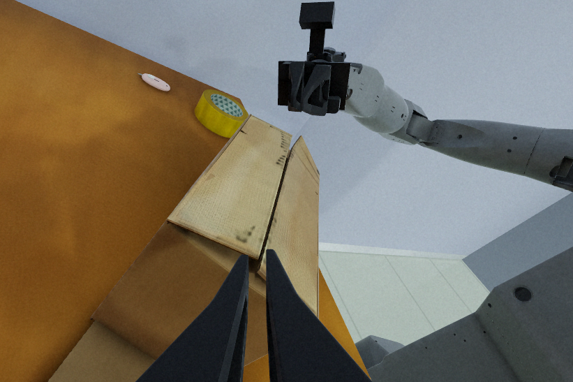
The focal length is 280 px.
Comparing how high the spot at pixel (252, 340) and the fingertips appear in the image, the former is lower.
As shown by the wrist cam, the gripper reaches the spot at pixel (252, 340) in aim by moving down.
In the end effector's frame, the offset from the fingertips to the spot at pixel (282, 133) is 2.4 centimetres right, 2.3 centimetres down and 21.8 centimetres forward.
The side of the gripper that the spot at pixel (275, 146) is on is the right.
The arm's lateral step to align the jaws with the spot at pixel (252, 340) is 0.3 centimetres left.
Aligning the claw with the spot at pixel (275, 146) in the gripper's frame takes 1.5 centimetres right and 2.2 centimetres down.
